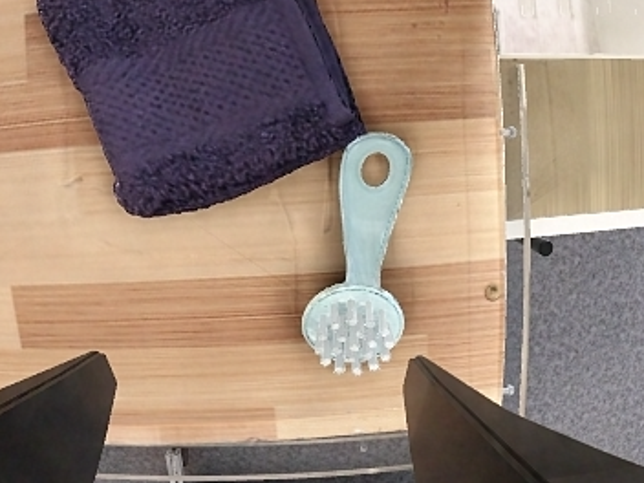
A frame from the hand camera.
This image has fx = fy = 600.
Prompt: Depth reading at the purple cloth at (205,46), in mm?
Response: 223 mm

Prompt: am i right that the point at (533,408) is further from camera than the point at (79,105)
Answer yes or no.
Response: yes

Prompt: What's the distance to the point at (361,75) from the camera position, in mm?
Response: 237 mm

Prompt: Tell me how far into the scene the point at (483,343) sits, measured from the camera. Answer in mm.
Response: 261 mm

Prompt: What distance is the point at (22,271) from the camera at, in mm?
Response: 247 mm

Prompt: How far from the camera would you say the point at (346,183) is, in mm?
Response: 242 mm

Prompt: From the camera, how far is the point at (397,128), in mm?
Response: 241 mm

